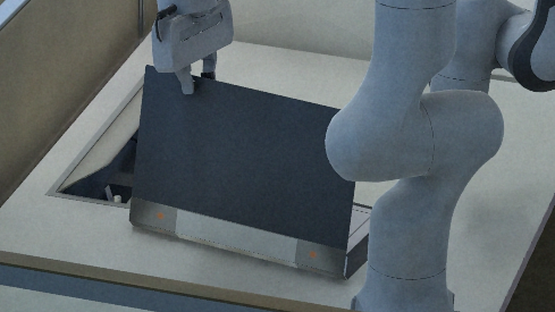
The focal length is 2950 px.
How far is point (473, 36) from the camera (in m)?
4.404
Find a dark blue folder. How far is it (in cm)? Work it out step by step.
Position in the image: (267, 188)
Opposite edges: (236, 251), (272, 93)
Span in the image = sqrt((272 - 236)^2 + (251 - 93)^2) = 162 px
Real span ≈ 25.4 cm
Depth = focal length * real span / span in the image = 2950 * 25.4 / 162 = 462.5 cm
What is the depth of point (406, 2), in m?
3.913
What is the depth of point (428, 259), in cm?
405.0
